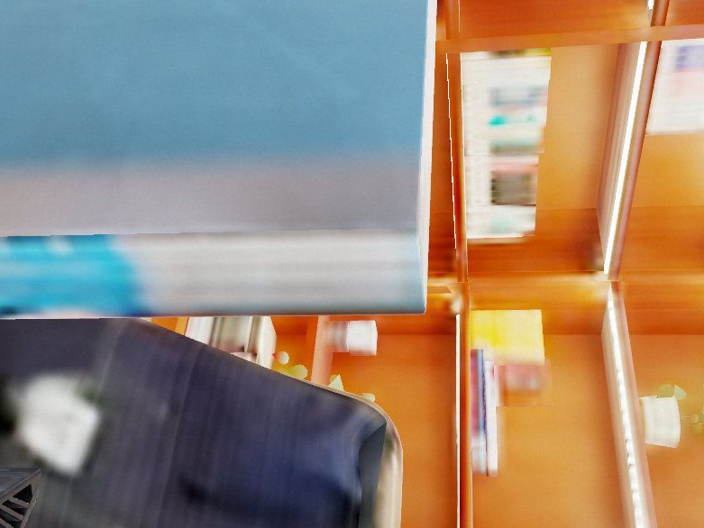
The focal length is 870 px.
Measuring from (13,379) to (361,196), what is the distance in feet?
2.180

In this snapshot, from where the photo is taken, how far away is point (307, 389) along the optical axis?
0.951 m

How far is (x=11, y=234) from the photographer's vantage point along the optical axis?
0.183 metres

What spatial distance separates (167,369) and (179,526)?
15.3 centimetres

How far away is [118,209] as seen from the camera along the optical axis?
184 mm

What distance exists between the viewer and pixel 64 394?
0.776 metres

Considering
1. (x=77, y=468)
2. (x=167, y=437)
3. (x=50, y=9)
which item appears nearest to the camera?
(x=50, y=9)

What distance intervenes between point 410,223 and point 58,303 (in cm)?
8.5

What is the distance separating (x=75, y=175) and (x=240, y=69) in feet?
0.167

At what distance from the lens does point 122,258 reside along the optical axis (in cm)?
18.4

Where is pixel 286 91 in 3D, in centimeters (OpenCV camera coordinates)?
(-1.6, -4.2, 20.9)

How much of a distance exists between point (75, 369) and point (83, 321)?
5.6cm

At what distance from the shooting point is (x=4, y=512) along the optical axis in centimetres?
15.5

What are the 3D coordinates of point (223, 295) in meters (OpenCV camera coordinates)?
(-0.028, 0.007, 0.190)

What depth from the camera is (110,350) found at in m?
0.828

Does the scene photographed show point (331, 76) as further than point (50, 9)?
No

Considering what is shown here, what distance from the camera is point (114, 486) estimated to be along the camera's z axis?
763 mm

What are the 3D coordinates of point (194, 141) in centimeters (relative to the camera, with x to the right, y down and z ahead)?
(-3.6, -2.8, 19.9)

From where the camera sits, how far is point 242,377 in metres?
0.919

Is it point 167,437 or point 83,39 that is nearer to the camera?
point 83,39

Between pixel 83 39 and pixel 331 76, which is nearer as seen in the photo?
pixel 331 76

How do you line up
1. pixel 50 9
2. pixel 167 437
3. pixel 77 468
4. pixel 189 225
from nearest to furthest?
pixel 189 225 → pixel 50 9 → pixel 77 468 → pixel 167 437
